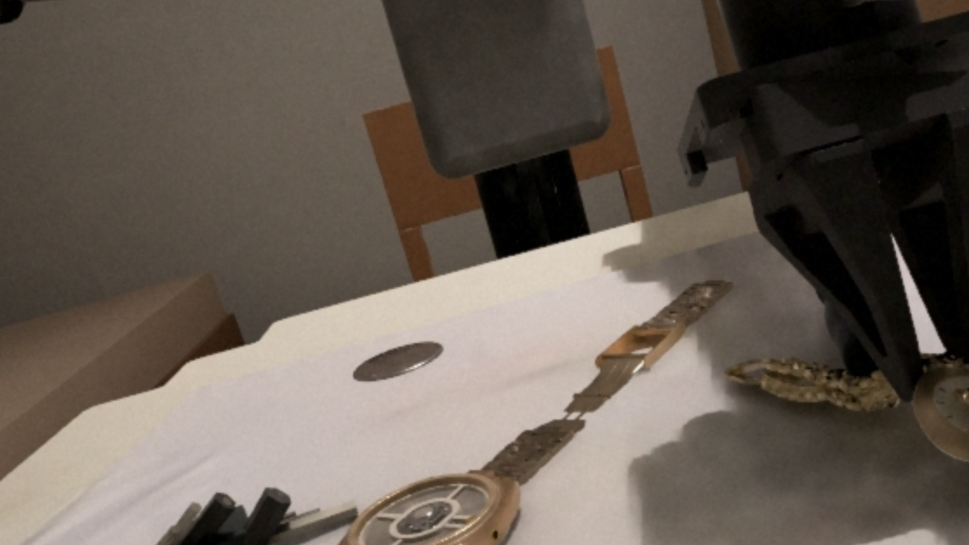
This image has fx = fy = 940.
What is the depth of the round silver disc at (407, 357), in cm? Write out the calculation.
Physical size ≈ 5.1 cm
Opposite edges: (353, 376), (442, 346)
Size in the image = √((442 − 353)² + (376 − 346)²) = 94 px
Distance = focal length × physical size ÷ size in the image = 940 × 5.1 ÷ 94 = 51.0 cm
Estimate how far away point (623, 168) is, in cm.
156.9
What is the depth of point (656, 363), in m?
0.417
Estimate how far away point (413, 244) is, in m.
1.565
